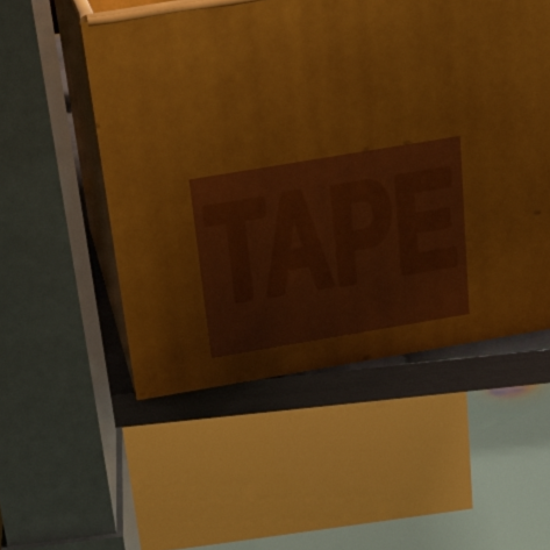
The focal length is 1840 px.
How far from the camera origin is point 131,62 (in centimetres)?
94.0

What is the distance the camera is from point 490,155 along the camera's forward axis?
1.001 metres

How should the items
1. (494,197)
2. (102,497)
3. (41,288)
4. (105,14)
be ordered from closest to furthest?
(41,288), (102,497), (105,14), (494,197)

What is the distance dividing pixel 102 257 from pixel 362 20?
0.259 m

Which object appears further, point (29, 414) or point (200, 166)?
point (200, 166)

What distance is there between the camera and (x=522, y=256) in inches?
40.68

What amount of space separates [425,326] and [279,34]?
0.198 m

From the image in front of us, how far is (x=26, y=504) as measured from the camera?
0.670 meters

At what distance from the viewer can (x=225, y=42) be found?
94.5cm

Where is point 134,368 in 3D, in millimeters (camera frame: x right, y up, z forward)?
(-78, -52, 1021)

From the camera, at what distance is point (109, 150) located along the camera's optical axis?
0.960 meters

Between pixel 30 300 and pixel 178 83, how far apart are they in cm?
33.7

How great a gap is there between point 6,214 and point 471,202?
0.443 meters

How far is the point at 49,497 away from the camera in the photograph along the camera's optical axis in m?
0.670

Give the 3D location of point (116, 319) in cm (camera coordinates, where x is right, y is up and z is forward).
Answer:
(-9.4, -2.6, 109.1)

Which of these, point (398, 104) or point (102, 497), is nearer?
point (102, 497)

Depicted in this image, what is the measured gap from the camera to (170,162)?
0.969m

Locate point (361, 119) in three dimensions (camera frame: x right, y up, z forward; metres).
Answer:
(0.046, 0.083, 0.978)

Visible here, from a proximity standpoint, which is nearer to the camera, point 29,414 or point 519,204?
point 29,414

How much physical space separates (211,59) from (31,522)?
34.4 cm

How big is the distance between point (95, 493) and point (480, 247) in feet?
1.342

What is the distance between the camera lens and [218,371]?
1.032 metres

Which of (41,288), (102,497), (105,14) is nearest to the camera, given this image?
(41,288)
